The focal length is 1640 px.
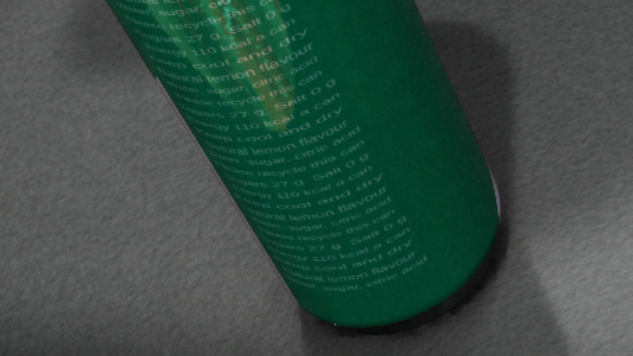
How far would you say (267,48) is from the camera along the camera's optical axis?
293mm

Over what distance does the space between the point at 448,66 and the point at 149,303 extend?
9.3 centimetres

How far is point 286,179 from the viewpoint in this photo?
1.042 feet

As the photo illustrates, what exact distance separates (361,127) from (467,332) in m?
0.062

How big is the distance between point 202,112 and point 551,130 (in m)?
0.104

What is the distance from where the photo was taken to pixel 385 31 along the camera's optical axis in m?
0.307

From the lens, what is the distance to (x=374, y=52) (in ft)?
1.002

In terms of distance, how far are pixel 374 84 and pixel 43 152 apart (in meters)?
0.159

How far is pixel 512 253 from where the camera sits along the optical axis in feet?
1.181

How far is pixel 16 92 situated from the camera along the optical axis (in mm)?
467

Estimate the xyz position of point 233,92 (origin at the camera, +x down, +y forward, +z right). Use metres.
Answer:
(-0.016, 0.301, -0.015)

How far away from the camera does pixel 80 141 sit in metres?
0.442

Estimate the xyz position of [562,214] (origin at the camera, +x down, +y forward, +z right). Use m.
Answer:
(0.008, 0.362, 0.055)

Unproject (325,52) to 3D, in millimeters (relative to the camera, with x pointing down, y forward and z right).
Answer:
(-23, 298, 2)

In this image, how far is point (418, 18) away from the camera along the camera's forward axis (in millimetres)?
322

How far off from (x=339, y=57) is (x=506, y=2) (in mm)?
126

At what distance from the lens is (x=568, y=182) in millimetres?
367
